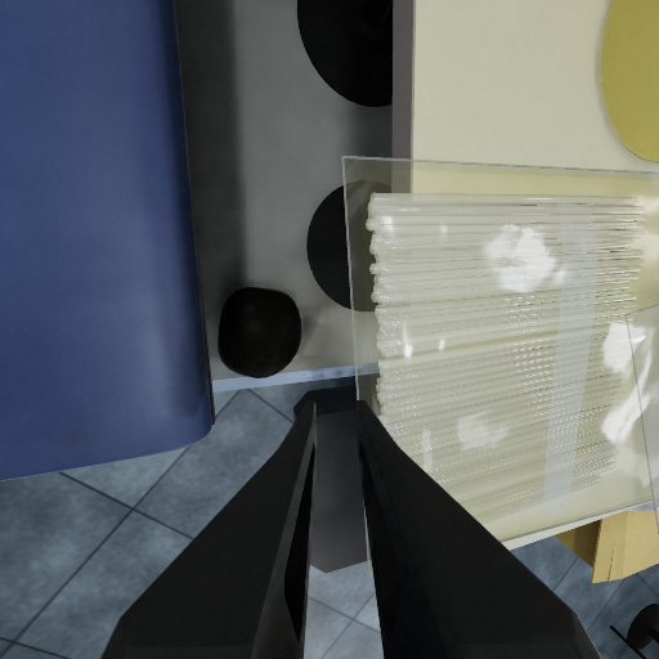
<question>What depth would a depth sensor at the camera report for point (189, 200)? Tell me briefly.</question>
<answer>About 0.438 metres.</answer>
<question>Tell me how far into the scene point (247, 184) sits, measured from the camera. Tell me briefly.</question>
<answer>0.822 metres.</answer>
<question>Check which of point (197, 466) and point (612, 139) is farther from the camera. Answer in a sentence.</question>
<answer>That would be point (197, 466).</answer>
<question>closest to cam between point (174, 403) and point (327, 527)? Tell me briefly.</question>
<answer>Should be point (174, 403).</answer>
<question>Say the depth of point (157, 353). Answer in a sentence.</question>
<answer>Its depth is about 0.416 metres.</answer>
